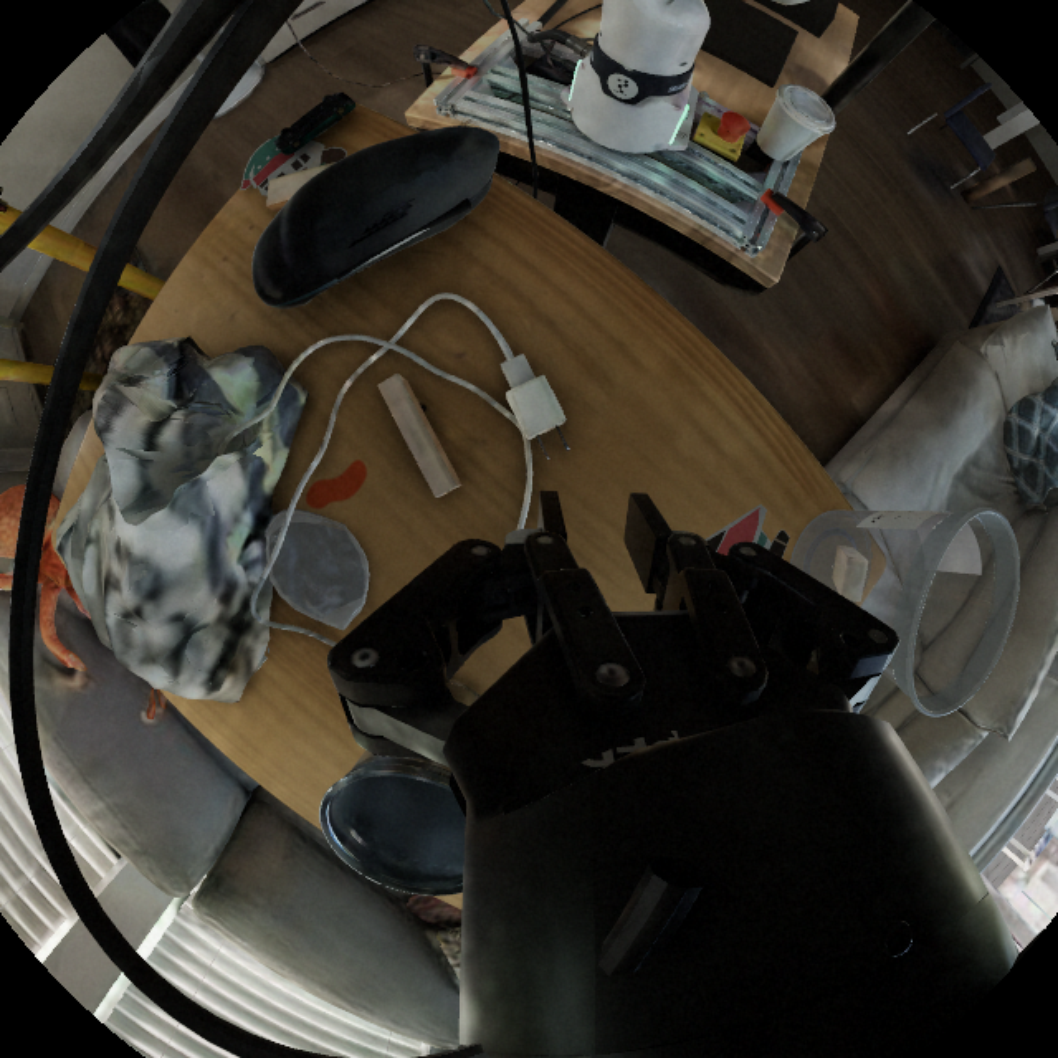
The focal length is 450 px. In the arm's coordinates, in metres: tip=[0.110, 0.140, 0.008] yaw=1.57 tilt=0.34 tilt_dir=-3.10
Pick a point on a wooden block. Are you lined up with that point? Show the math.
Wooden block: at (395, 386)
Where the gripper would land: (565, 498)
Offset right in the picture ≈ -0.100 m
Offset up in the picture ≈ 0.065 m
Picture right, in the arm's axes = (cos(yaw), sin(yaw)) = (cos(1.57), sin(1.57)) = (0.001, 1.000)
Picture up, in the arm's axes = (-sin(yaw), cos(yaw)) = (-1.000, 0.001)
Move = offset right * picture right + offset up * picture up = -0.100 * (0.001, 1.000) + 0.065 * (-1.000, 0.001) = (-0.065, -0.100) m
Target = tip + move = (0.110, 0.140) + (-0.065, -0.100) = (0.045, 0.040) m
Distance to move = sqrt((-0.065)^2 + (-0.100)^2) = 0.119 m
Lined up (within 0.02 m)? 0.119 >= 0.02, so no
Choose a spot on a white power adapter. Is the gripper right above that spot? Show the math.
White power adapter: at (536, 394)
Where the gripper would land: (565, 498)
Offset right in the picture ≈ -0.020 m
Offset up in the picture ≈ 0.059 m
Picture right, in the arm's axes = (cos(yaw), sin(yaw)) = (cos(1.57), sin(1.57)) = (0.001, 1.000)
Picture up, in the arm's axes = (-sin(yaw), cos(yaw)) = (-1.000, 0.001)
Move = offset right * picture right + offset up * picture up = -0.020 * (0.001, 1.000) + 0.059 * (-1.000, 0.001) = (-0.059, -0.020) m
Target = tip + move = (0.110, 0.140) + (-0.059, -0.020) = (0.051, 0.120) m
Distance to move = sqrt((-0.059)^2 + (-0.020)^2) = 0.062 m
Lined up (within 0.02 m)? 0.062 >= 0.02, so no
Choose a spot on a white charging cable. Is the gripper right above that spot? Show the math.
White charging cable: at (518, 371)
Where the gripper would land: (565, 498)
Offset right in the picture ≈ -0.030 m
Offset up in the picture ≈ 0.073 m
Picture right, in the arm's axes = (cos(yaw), sin(yaw)) = (cos(1.57), sin(1.57)) = (0.001, 1.000)
Picture up, in the arm's axes = (-sin(yaw), cos(yaw)) = (-1.000, 0.001)
Move = offset right * picture right + offset up * picture up = -0.030 * (0.001, 1.000) + 0.073 * (-1.000, 0.001) = (-0.073, -0.030) m
Target = tip + move = (0.110, 0.140) + (-0.073, -0.030) = (0.037, 0.110) m
Distance to move = sqrt((-0.073)^2 + (-0.030)^2) = 0.079 m
Lined up (within 0.02 m)? 0.079 >= 0.02, so no
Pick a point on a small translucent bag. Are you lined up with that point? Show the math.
Small translucent bag: at (328, 594)
Where the gripper would land: (565, 498)
Offset right in the picture ≈ -0.150 m
Offset up in the picture ≈ -0.062 m
Picture right, in the arm's axes = (cos(yaw), sin(yaw)) = (cos(1.57), sin(1.57)) = (0.001, 1.000)
Picture up, in the arm's axes = (-sin(yaw), cos(yaw)) = (-1.000, 0.001)
Move = offset right * picture right + offset up * picture up = -0.150 * (0.001, 1.000) + (-0.062) * (-1.000, 0.001) = (0.062, -0.150) m
Target = tip + move = (0.110, 0.140) + (0.062, -0.150) = (0.172, -0.010) m
Distance to move = sqrt(0.062^2 + (-0.150)^2) = 0.162 m
Lined up (within 0.02 m)? 0.162 >= 0.02, so no
